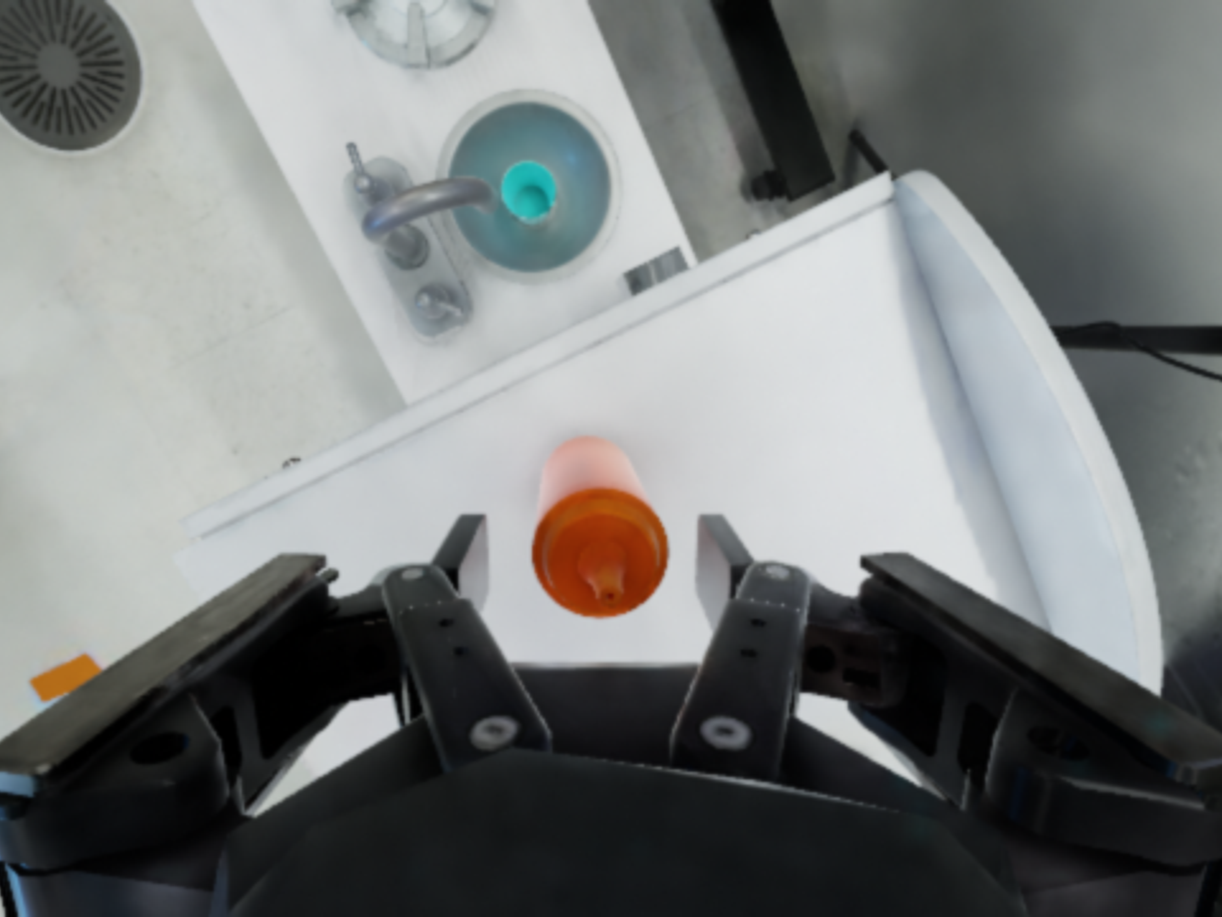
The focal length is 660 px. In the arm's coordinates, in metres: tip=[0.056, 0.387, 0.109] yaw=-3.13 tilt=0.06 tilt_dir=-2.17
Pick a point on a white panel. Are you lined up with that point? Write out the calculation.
White panel: at (1078, 480)
Going straight down, the gripper lands at: (580, 481)
Gap right in the image ≈ 0.158 m
Gap up in the image ≈ 0.009 m
Image right, in the arm's axes = (cos(yaw), sin(yaw)) = (cos(-3.13), sin(-3.13)) = (-1.000, -0.012)
Image up, in the arm's axes = (-sin(yaw), cos(yaw)) = (0.012, -1.000)
Move = gap right × image right + gap up × image up = 0.158 × (-1.000, -0.012) + 0.009 × (0.012, -1.000) = (-0.158, -0.011) m
New position = tip + move = (0.056, 0.387) + (-0.158, -0.011) = (-0.102, 0.376) m
Distance to move = √((-0.158)² + (-0.011)²) = 0.158 m
Lined up (within 0.02 m)? 0.158 ≥ 0.02, so no
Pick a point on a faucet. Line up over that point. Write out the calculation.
Faucet: at (383, 217)
Going straight down, the gripper lands at: (580, 481)
Gap right in the image ≈ -0.125 m
Gap up in the image ≈ 0.129 m
Image right, in the arm's axes = (cos(yaw), sin(yaw)) = (cos(-3.13), sin(-3.13)) = (-1.000, -0.012)
Image up, in the arm's axes = (-sin(yaw), cos(yaw)) = (0.012, -1.000)
Move = gap right × image right + gap up × image up = -0.125 × (-1.000, -0.012) + 0.129 × (0.012, -1.000) = (0.127, -0.128) m
New position = tip + move = (0.056, 0.387) + (0.127, -0.128) = (0.183, 0.259) m
Distance to move = √(0.127² + (-0.128)²) = 0.180 m
Lined up already (within 0.02 m)? 0.180 ≥ 0.02, so no
